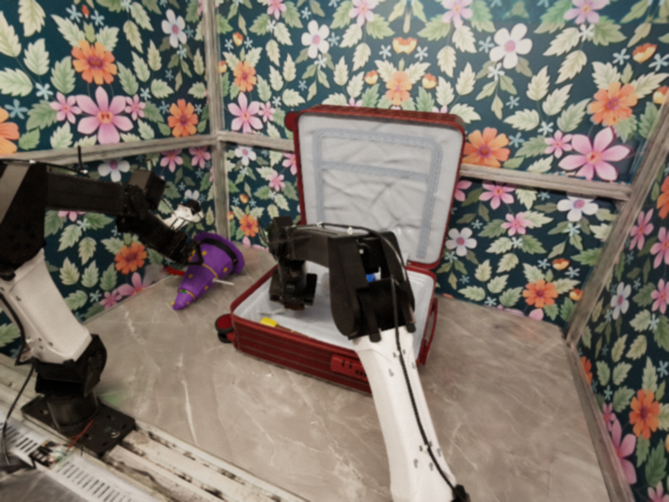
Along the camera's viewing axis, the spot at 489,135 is 907 millimeters out.
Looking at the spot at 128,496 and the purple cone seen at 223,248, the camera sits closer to the spot at 128,496.
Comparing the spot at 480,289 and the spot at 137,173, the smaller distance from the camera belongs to the spot at 137,173.
